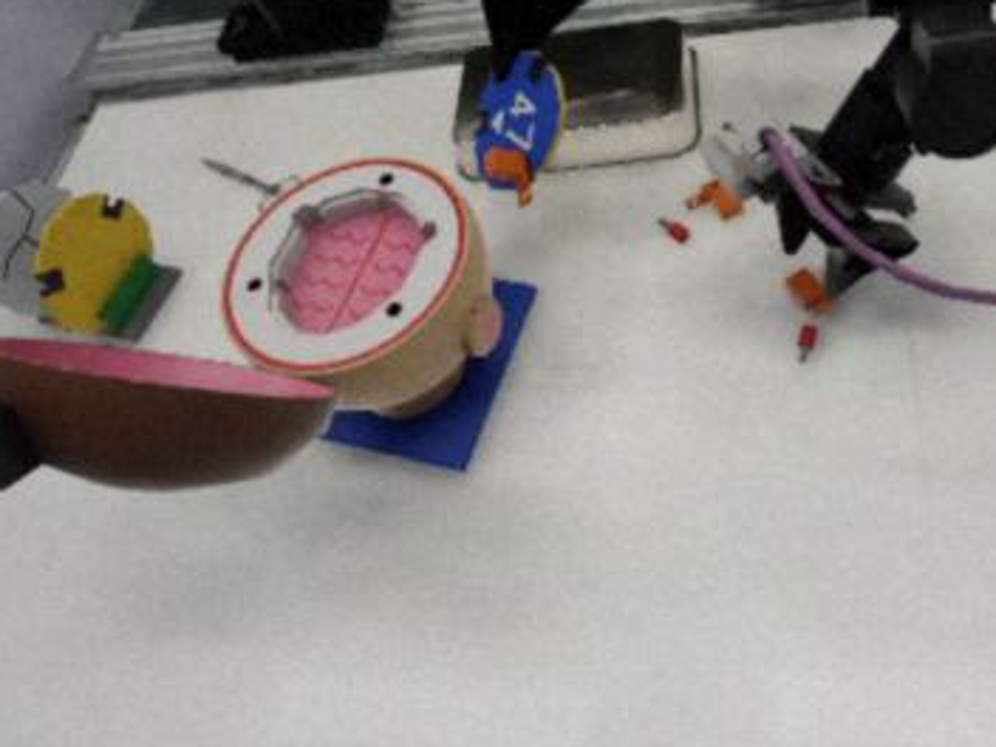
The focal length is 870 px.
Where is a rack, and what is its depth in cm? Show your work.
Pixel: (137, 292)
Edge pixels: (111, 339), (159, 266)
Apparent span = sqrt((159 - 111)^2 + (339 - 266)^2) = 87 px
Real span ≈ 7.9 cm
Distance from the camera = focal length * real span / apparent span = 870 * 7.9 / 87 = 79.0 cm
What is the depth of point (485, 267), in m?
0.628
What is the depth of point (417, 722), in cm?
57.9
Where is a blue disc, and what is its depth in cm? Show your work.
Pixel: (513, 108)
Edge pixels: (509, 191), (531, 51)
Apparent span = sqrt((531 - 509)^2 + (191 - 51)^2) = 142 px
Real span ≈ 11.3 cm
Distance from the camera = focal length * real span / apparent span = 870 * 11.3 / 142 = 69.2 cm
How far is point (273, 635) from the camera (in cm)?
63.1
